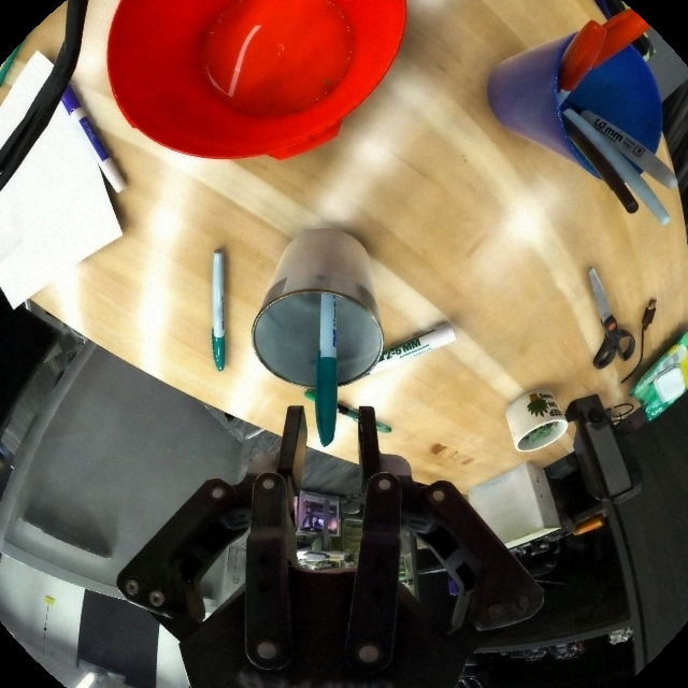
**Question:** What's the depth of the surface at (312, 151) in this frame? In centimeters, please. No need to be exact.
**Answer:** About 18 cm.

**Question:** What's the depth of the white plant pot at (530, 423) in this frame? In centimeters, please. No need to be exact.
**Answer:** About 33 cm.

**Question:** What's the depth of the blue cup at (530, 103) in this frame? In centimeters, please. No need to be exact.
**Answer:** About 10 cm.

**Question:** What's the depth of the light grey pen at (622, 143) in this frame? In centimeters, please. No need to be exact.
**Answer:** About 8 cm.

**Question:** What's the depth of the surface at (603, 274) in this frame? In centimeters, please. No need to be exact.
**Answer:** About 23 cm.

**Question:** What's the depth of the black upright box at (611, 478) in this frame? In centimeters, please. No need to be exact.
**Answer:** About 28 cm.

